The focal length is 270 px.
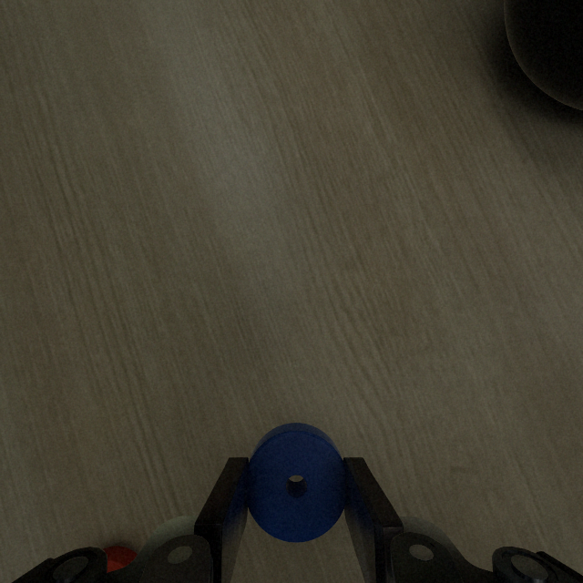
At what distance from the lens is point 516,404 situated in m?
0.157

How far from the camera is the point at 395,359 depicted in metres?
0.158

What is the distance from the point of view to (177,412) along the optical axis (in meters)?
0.153

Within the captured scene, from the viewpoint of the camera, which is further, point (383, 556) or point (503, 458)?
point (503, 458)

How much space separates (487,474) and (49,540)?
0.246 metres

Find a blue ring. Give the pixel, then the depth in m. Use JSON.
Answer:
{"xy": [298, 455], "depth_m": 0.096}

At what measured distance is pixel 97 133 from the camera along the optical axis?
0.559ft

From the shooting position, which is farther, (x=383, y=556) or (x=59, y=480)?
(x=59, y=480)

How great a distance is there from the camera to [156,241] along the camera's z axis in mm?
163

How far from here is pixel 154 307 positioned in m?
0.159

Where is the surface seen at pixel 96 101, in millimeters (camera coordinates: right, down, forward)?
(-127, -123, 173)

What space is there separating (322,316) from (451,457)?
0.109 meters

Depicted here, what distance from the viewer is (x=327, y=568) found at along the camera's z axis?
0.478ft

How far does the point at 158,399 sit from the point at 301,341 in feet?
0.293

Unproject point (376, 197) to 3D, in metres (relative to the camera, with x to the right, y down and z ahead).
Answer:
(0.054, -0.060, 0.169)

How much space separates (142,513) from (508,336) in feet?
0.769

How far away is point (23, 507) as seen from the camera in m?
0.147
